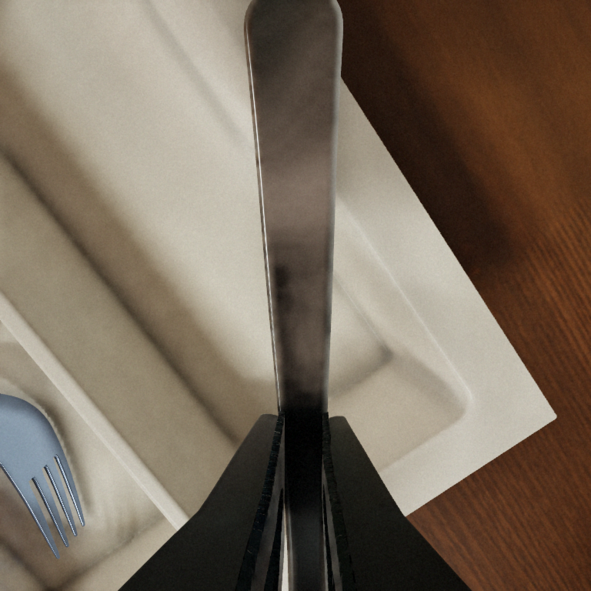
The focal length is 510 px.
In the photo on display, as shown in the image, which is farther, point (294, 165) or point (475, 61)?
point (475, 61)

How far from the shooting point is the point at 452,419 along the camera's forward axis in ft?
0.53

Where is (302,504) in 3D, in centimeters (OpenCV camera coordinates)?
(0.1, 4.0, 9.8)

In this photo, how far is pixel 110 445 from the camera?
15.6 centimetres

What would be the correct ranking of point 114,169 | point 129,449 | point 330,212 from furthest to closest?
point 114,169 → point 129,449 → point 330,212

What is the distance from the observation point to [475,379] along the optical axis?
158 mm

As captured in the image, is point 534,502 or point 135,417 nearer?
point 135,417

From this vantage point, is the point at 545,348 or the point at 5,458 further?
the point at 545,348

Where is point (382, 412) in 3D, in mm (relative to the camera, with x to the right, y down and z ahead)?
(32, 42, 184)

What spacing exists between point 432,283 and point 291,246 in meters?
0.07

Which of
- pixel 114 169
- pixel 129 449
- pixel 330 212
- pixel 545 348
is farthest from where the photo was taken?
pixel 545 348

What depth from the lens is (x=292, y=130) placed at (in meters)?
0.10

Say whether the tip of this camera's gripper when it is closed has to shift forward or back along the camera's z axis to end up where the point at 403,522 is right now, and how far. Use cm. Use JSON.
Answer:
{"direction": "back", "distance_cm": 3.9}

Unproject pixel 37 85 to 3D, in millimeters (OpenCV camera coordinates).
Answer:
(-93, -75, 182)

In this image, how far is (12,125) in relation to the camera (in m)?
0.18

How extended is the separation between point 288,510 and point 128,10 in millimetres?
174

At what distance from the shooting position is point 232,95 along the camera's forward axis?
0.17m

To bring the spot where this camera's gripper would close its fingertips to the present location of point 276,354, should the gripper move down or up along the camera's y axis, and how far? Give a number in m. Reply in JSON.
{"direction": "up", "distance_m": 0.017}

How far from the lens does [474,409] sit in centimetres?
15.9

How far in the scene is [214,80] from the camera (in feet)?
0.57

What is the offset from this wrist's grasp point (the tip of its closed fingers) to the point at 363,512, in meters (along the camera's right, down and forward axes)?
(0.007, -0.001, -0.037)

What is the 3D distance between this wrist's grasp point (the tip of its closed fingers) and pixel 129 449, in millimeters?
79

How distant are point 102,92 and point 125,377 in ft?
0.34

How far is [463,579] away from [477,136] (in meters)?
0.19

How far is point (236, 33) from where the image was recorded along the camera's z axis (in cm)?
13.8

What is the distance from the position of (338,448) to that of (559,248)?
16.5cm

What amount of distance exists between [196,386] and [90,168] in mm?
93
